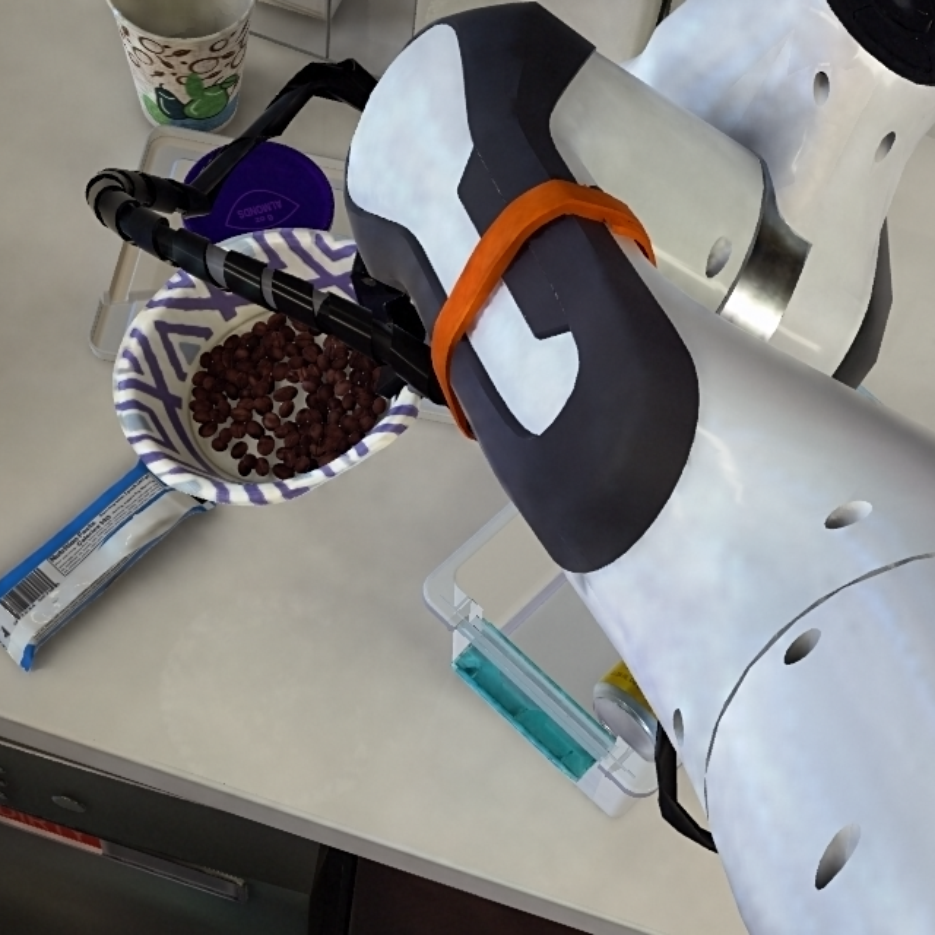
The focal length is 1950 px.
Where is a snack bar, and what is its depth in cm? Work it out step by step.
Pixel: (92, 539)
Edge pixels: (65, 526), (114, 581)
Size in pixels = √((114 - 65)² + (581 - 526)²) = 74 px
Real size ≈ 4.1 cm
Depth = focal length · real size / size in pixels = 1950 · 4.1 / 74 = 108.0 cm
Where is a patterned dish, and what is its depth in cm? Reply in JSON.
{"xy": [158, 403], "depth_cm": 91.8}
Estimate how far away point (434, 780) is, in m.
1.071
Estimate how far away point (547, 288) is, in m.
0.492
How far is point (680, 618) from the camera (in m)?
0.440
